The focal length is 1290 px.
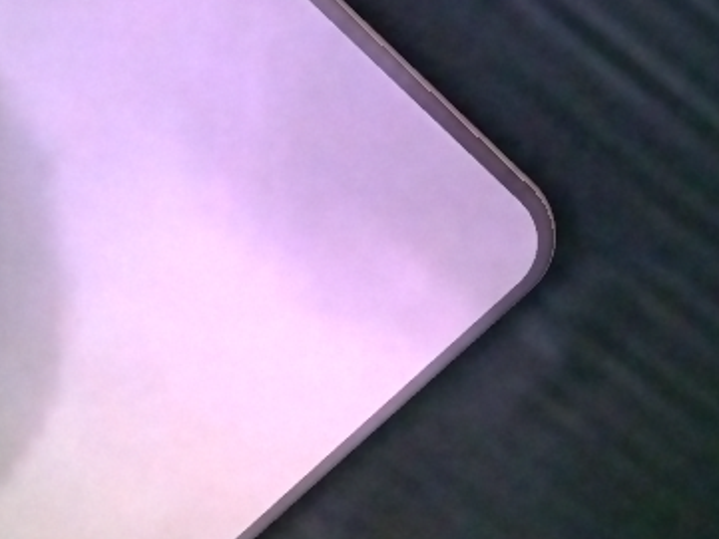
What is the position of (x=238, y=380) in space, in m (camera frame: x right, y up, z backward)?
(-0.018, -0.017, -0.195)

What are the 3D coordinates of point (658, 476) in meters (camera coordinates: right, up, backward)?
(0.046, -0.032, -0.200)

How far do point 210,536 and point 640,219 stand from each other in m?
0.082

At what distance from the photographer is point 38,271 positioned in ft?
0.636

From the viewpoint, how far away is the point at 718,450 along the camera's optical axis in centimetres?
19.8

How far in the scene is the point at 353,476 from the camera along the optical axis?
8.11 inches

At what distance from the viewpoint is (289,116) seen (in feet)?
0.598

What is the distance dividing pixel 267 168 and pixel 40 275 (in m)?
0.039

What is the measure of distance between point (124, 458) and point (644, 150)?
92mm

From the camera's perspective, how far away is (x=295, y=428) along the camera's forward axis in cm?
19.7

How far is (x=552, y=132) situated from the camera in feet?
0.610

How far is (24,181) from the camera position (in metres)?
0.190

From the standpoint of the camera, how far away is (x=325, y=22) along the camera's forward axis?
17.8cm

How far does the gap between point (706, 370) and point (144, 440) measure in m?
0.086

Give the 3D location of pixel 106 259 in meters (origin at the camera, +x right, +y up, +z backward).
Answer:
(-0.038, 0.001, -0.192)

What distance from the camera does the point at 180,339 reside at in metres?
0.194
